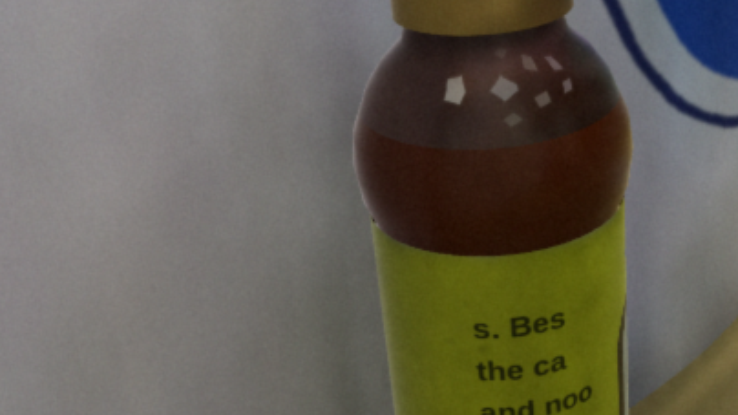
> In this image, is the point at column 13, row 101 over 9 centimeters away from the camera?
Yes.
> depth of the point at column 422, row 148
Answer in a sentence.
The estimated depth of the point at column 422, row 148 from the camera is 17.2 centimeters.
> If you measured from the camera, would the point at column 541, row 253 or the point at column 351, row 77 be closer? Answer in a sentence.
Of the point at column 541, row 253 and the point at column 351, row 77, the camera is closer to the point at column 541, row 253.
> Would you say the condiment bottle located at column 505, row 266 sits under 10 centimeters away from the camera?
No.
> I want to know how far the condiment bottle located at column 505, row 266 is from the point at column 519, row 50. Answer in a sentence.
A straight line from the condiment bottle located at column 505, row 266 to the point at column 519, row 50 would be 3.6 centimeters long.
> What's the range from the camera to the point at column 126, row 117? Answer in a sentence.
The distance from the camera to the point at column 126, row 117 comes out to 19.1 centimeters.
